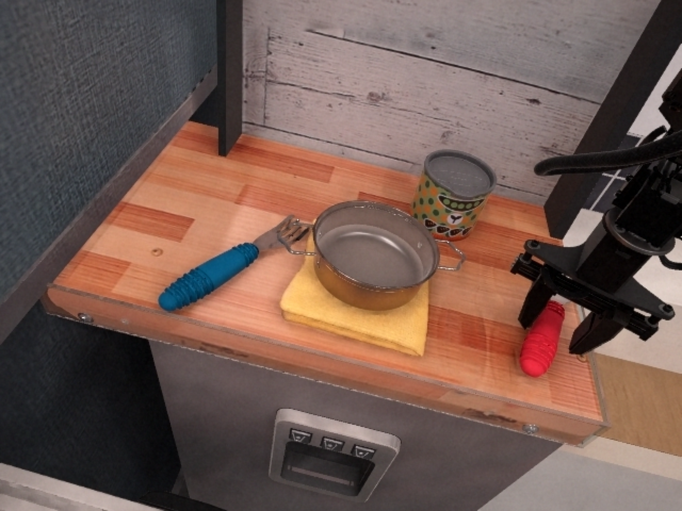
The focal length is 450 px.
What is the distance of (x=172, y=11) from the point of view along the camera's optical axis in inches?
16.64

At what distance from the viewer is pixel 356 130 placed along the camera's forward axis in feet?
1.577

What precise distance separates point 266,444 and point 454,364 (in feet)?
0.798

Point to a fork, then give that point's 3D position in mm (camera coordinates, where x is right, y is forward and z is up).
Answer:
[192,291], at (-108, 328, -26)

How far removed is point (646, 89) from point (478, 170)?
142 mm

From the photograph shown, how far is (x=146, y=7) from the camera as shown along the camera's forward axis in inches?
14.91

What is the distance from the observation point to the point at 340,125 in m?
0.480

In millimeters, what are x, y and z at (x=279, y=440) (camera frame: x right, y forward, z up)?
(-59, 435, -178)

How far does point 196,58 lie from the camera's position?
50.1 centimetres

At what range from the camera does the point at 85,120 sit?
333 millimetres

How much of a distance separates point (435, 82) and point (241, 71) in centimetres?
19.3

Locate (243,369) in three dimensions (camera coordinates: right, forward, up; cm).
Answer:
(-8.1, 37.5, -9.5)

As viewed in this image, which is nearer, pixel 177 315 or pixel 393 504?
pixel 177 315

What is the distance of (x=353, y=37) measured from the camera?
16.39 inches

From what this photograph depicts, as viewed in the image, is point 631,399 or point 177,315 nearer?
point 177,315

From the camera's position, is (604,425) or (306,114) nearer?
(604,425)

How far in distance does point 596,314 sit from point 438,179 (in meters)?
0.170

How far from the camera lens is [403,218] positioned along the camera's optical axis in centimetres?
38.8

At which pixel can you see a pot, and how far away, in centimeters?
(370, 258), 38.5 centimeters
